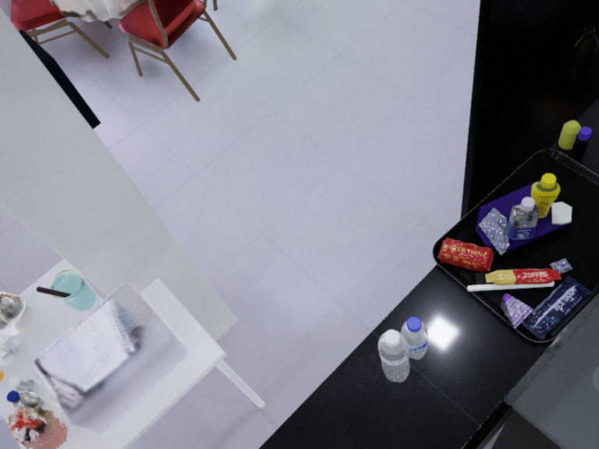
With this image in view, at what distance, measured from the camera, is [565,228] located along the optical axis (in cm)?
141.2

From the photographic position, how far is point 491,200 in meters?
1.500

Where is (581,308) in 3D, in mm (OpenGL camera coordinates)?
(645, -192, -1304)

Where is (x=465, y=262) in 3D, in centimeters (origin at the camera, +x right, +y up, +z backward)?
(40.4, -9.2, -138.9)

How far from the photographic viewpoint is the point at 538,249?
4.623 ft

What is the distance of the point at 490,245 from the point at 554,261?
0.156m

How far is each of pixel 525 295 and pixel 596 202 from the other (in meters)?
0.322

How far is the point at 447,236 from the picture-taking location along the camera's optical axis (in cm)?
146.4

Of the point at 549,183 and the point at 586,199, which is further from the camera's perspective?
the point at 586,199

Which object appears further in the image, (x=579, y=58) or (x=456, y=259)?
(x=579, y=58)

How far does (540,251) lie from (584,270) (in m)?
0.107

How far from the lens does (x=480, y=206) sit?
1460mm

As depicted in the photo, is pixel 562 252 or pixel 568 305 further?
pixel 562 252

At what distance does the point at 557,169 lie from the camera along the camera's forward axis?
4.966ft

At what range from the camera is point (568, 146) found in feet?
5.009

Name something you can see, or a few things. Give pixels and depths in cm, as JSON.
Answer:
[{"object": "dark bottle", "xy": [583, 57], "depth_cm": 148.9}, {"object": "purple triangular packet", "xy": [518, 310], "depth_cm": 131.0}, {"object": "red biscuit packet", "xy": [480, 262], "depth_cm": 137.3}, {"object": "small white block", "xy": [565, 212], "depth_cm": 139.9}, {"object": "dark blue snack packet", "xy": [554, 302], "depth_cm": 131.3}]

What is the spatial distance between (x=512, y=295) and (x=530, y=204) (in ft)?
0.753

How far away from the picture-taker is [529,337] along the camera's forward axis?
129.3 centimetres
